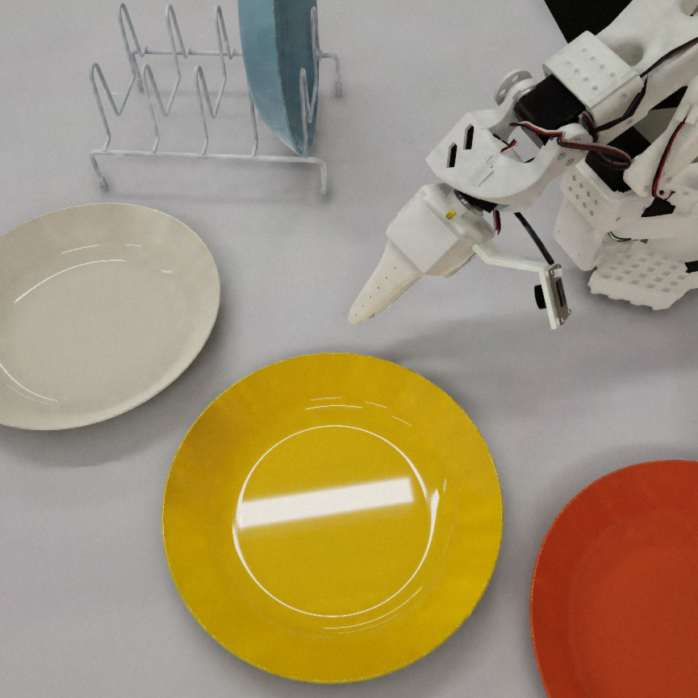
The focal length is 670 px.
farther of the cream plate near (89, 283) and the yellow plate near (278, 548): cream plate
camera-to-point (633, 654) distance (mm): 377
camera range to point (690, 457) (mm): 445
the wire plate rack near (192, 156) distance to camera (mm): 547
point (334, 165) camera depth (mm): 600
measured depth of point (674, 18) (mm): 352
